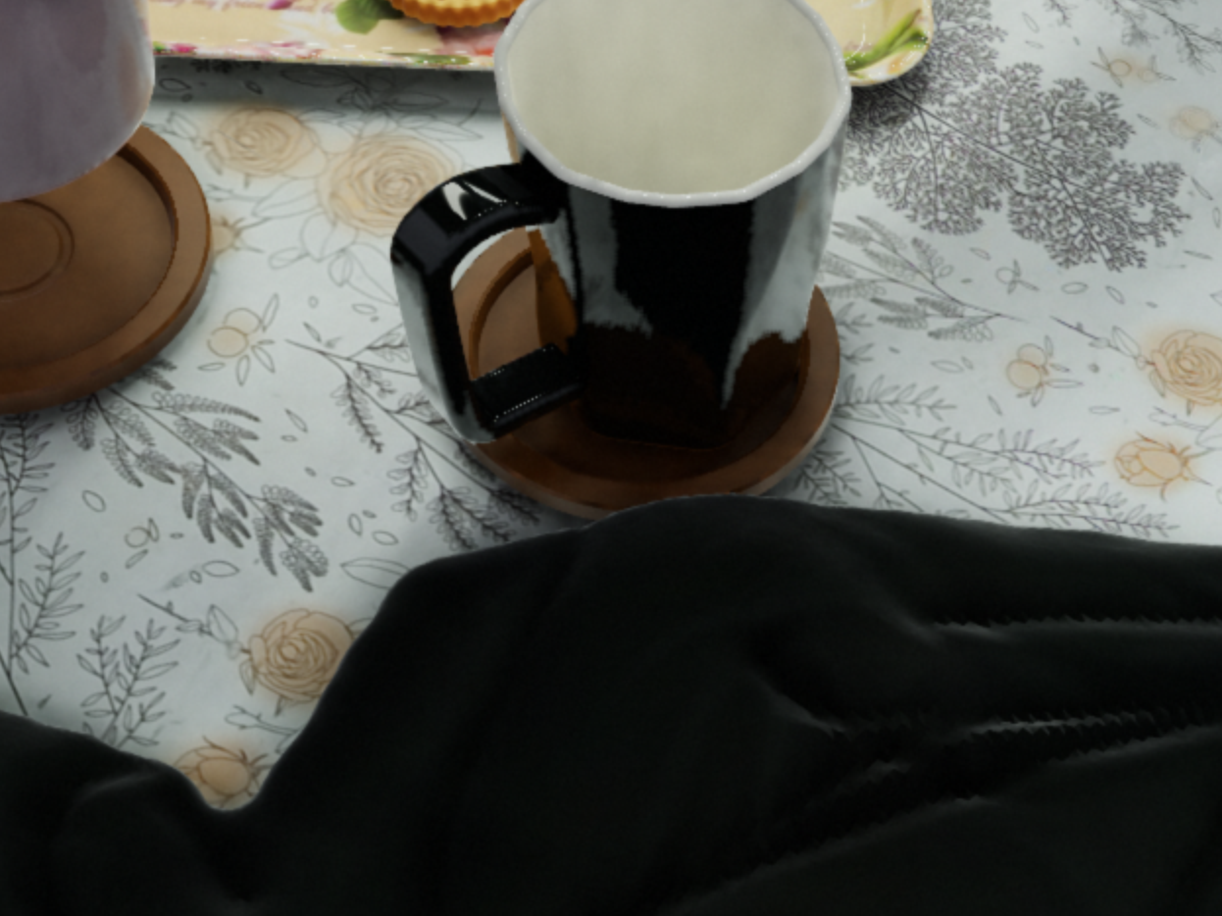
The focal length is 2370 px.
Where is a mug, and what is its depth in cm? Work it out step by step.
Location: (640, 140)
Endpoints: (414, 204), (831, 219)
Apparent span = sqrt((831 - 414)**2 + (219 - 204)**2) = 417 px
Physical span ~ 10.3 cm
Distance = focal length * physical span / apparent span = 2370 * 10.3 / 417 = 58.5 cm
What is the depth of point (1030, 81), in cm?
74.2
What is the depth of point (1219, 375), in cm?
68.7
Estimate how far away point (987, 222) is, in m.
0.708
